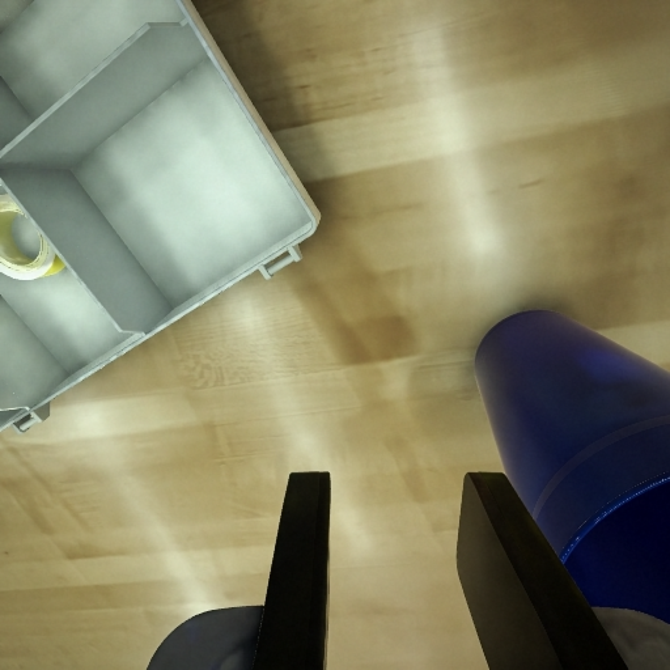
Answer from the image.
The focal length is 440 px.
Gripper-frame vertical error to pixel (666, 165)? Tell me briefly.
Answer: Move the gripper 75 mm up.
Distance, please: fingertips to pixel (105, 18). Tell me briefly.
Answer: Roughly 253 mm.
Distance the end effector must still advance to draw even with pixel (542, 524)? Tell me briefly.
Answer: 38 mm.
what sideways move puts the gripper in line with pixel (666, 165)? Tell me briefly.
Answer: Probably 150 mm right.
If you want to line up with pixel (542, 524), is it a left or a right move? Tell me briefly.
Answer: I'd say right.
